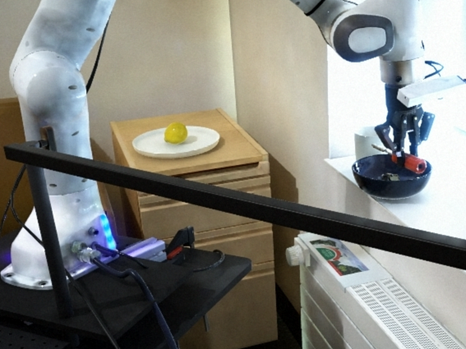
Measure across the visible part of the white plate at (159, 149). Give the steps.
Actual size ≈ 26.2 cm
Opposite edges: (133, 145), (219, 138)
Apparent size = sqrt((219 - 133)^2 + (145 - 138)^2) = 86 px
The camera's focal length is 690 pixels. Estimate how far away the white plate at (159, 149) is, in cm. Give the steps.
Distance from the camera = focal length * actual size / apparent size = 690 * 26.2 / 86 = 210.2 cm
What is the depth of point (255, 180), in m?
2.041
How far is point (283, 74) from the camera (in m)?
2.110
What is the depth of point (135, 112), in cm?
258.6
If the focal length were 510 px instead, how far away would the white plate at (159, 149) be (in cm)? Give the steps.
Distance from the camera = focal length * actual size / apparent size = 510 * 26.2 / 86 = 155.4 cm
